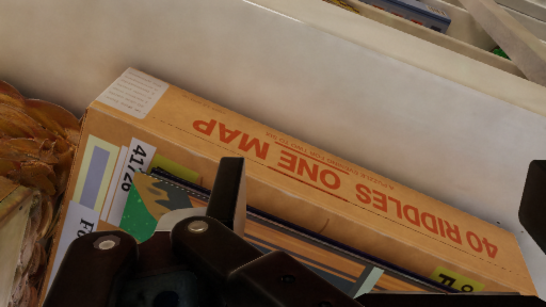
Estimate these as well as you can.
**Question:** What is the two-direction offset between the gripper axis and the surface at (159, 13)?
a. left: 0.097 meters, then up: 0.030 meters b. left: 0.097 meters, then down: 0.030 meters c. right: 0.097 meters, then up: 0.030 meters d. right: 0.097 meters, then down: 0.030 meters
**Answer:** a. left: 0.097 meters, then up: 0.030 meters

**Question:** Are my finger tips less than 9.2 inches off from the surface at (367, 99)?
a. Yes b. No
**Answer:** a. Yes

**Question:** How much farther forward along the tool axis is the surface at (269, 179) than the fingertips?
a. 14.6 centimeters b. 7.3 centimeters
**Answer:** b. 7.3 centimeters

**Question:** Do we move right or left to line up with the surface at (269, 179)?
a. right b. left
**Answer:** b. left

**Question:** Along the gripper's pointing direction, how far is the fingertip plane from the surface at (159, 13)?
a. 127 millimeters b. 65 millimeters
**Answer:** a. 127 millimeters

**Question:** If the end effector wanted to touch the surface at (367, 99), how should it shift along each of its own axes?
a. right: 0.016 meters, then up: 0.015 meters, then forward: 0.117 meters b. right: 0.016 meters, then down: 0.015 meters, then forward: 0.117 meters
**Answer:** b. right: 0.016 meters, then down: 0.015 meters, then forward: 0.117 meters

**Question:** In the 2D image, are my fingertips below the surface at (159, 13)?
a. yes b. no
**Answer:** a. yes

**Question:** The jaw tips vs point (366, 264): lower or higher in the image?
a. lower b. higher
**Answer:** b. higher

